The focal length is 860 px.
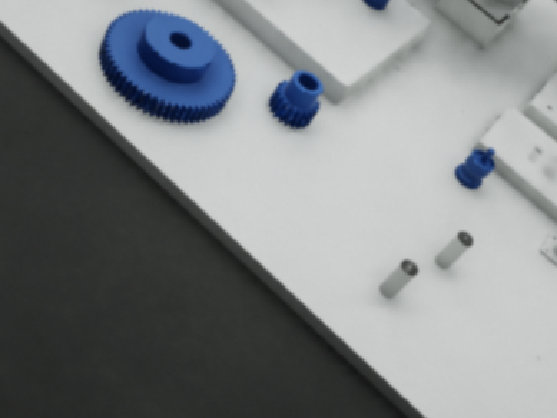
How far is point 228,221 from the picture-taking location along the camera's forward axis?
352mm

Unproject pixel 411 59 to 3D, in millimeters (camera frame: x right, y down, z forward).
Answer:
(76, -85, 488)

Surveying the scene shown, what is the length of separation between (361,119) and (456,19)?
0.138 metres

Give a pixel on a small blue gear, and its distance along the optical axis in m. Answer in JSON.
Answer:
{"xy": [302, 86], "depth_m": 0.406}

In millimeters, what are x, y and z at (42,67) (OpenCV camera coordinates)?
(-101, -60, 363)

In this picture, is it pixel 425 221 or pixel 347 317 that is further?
pixel 425 221

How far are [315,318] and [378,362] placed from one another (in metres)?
0.030

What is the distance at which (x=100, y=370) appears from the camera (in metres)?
0.296

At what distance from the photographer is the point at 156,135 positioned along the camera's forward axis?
0.364 metres

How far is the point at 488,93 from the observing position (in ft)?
1.643

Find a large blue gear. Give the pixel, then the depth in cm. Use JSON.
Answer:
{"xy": [188, 57], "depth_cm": 37.1}

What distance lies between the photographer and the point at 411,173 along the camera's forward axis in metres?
0.424

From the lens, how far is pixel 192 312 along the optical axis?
32.6 cm

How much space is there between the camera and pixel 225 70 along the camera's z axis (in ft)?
1.291

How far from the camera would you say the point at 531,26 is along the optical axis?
1.896 ft

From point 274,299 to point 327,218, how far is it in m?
0.050

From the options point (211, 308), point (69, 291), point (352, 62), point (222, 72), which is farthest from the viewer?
point (352, 62)

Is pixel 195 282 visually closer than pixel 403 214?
Yes

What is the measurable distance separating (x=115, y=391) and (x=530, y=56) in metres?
0.371
